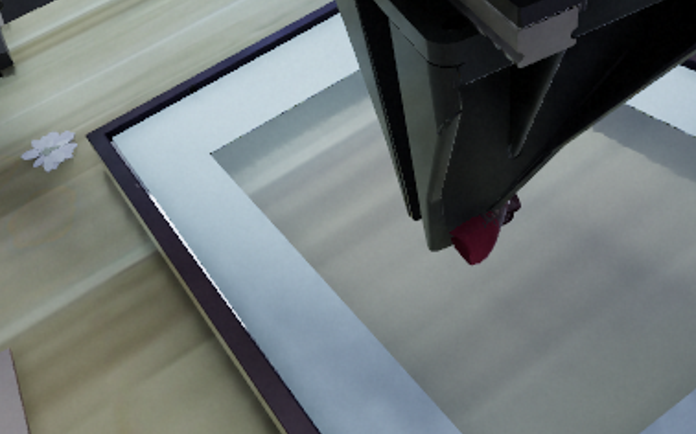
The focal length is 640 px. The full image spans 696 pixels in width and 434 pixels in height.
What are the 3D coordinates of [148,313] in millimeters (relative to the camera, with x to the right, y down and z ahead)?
(-84, 40, 261)

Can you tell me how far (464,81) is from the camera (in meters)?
0.112

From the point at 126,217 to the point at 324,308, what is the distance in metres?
0.128

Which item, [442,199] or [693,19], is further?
[442,199]

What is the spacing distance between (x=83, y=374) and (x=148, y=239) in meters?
0.069

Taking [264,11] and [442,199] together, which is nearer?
[442,199]

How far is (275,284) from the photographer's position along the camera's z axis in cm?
23.7

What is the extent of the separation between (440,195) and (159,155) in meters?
0.178

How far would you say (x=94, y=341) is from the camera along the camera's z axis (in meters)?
0.255

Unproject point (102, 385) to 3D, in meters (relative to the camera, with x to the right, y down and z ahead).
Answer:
(-0.095, 0.065, 0.241)

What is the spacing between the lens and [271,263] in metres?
0.244

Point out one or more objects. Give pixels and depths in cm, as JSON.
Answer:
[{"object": "red pink flower", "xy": [475, 247], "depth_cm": 17.5}, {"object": "white pressed flower", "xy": [45, 149], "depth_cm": 34.4}]

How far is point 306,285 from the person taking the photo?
0.771ft

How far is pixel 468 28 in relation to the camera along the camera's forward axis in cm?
10.5

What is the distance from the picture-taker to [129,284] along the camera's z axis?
0.273 meters

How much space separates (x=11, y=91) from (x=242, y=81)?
18.2 cm

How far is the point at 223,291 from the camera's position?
0.238 metres
